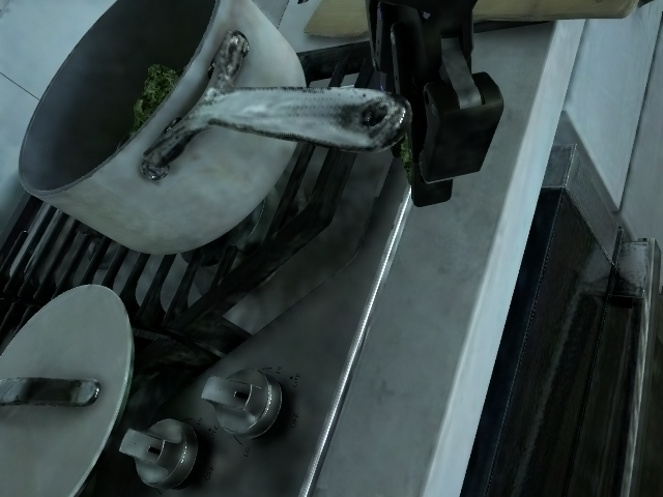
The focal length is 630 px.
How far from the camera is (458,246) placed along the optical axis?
0.388 m

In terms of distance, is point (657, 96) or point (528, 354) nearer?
point (528, 354)

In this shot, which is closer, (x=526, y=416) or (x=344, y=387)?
(x=344, y=387)

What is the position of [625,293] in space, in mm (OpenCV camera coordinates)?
(256, 39, 548)

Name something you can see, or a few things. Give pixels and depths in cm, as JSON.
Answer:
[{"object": "open white pot", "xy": [189, 159], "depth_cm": 37.7}, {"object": "stove knob", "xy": [166, 467], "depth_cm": 38.5}, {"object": "hob grate", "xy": [254, 270], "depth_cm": 42.1}]

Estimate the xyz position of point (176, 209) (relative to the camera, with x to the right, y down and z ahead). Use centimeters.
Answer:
(-9.8, -2.5, 39.8)

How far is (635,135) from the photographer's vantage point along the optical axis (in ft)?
2.071

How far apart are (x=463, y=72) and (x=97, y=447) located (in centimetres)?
32.5

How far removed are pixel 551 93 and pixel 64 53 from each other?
2.105 ft

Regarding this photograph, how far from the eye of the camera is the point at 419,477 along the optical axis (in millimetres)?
332

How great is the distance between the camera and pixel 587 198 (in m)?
0.506

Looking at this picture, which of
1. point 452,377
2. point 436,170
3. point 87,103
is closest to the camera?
point 436,170

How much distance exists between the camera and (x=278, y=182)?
535 mm

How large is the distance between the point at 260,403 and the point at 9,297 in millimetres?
427

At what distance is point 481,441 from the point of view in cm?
41.2

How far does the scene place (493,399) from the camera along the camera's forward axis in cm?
42.1

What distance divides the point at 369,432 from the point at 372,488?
0.102ft

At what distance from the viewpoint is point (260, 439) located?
39.3 centimetres
